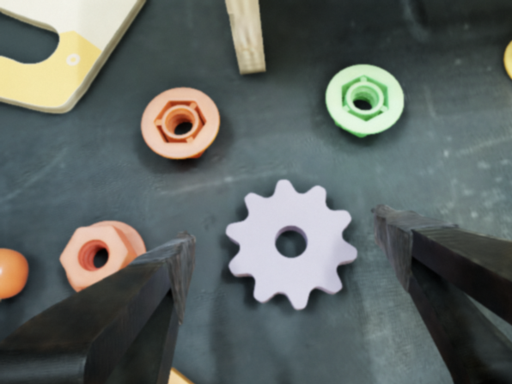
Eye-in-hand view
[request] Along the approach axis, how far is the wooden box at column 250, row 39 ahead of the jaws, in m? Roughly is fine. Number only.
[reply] 0.06
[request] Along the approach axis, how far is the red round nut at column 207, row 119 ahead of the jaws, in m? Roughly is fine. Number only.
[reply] 0.05
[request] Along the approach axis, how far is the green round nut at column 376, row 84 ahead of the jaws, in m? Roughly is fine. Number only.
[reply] 0.06
